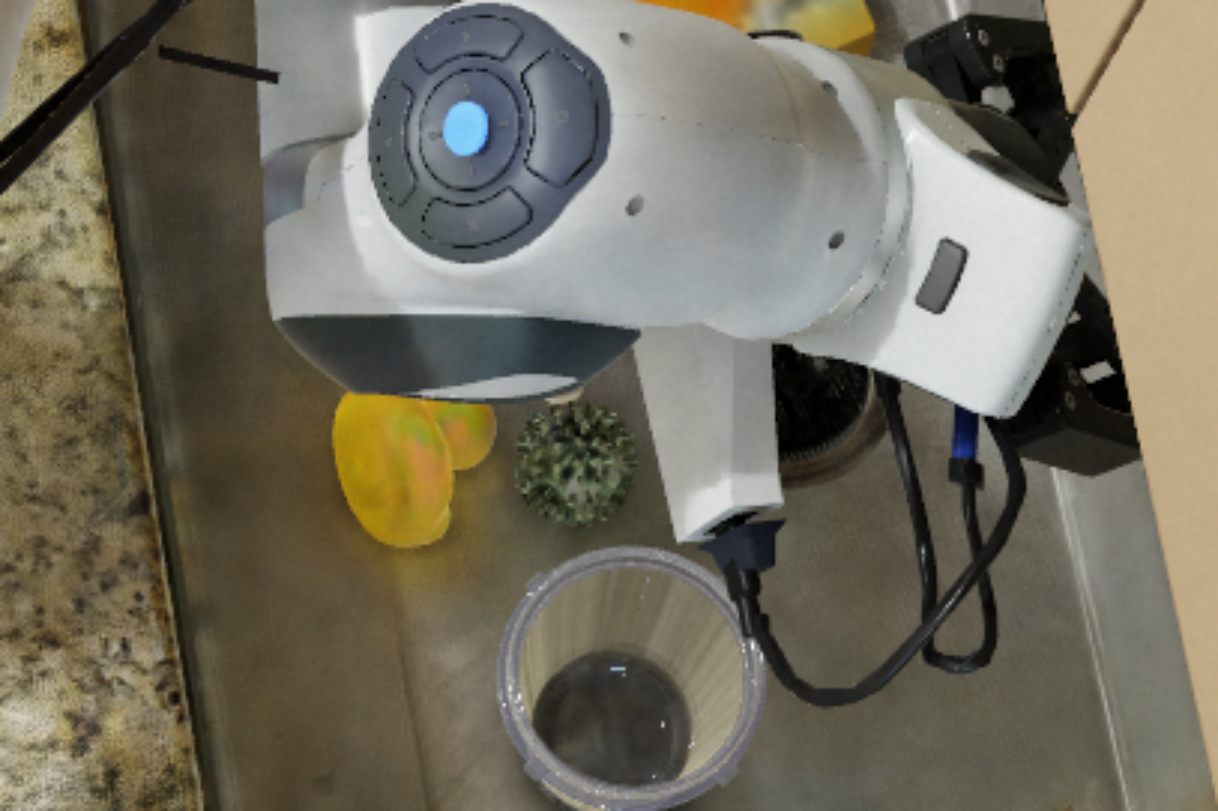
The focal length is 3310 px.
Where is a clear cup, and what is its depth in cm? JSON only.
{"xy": [609, 668], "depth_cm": 142.7}
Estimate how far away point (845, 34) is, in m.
1.478
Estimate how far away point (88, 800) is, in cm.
124.8
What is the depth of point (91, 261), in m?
1.293
